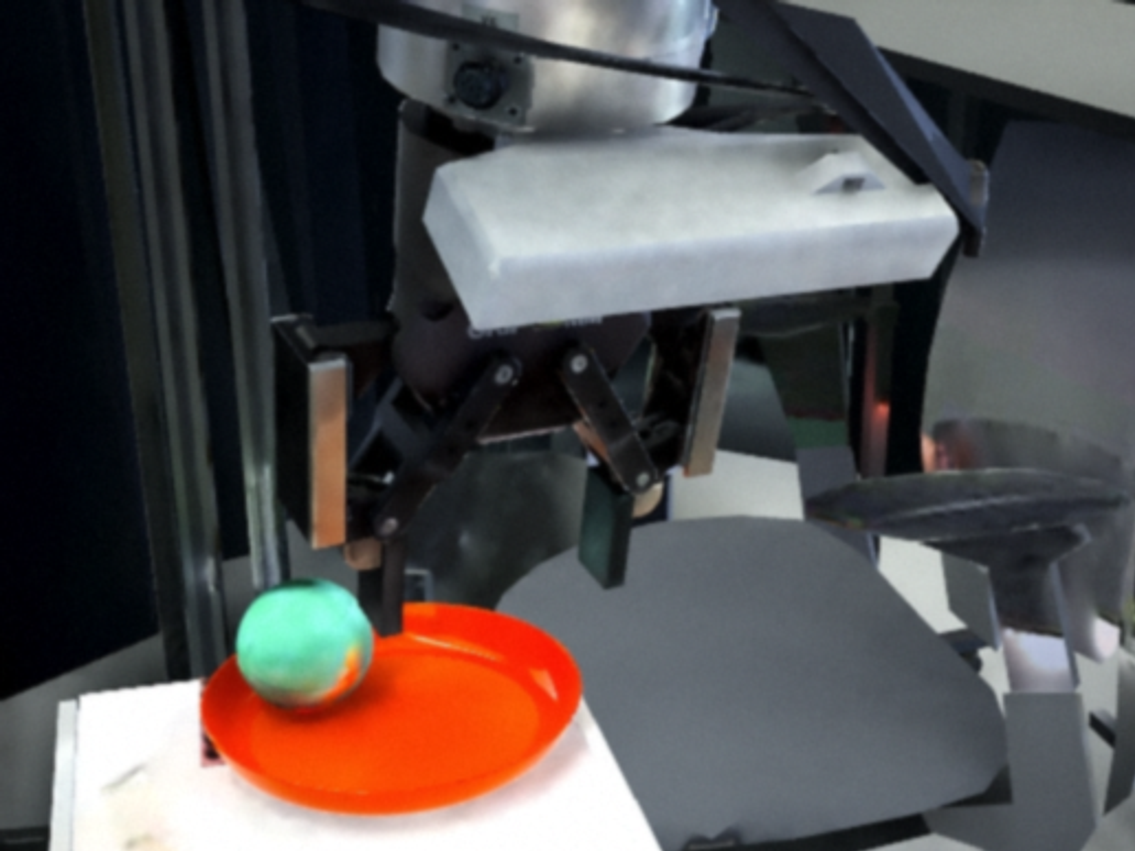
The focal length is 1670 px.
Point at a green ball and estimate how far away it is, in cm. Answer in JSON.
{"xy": [298, 671], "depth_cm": 80.5}
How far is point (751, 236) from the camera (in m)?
0.402
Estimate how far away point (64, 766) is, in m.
0.781
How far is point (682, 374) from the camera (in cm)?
53.9
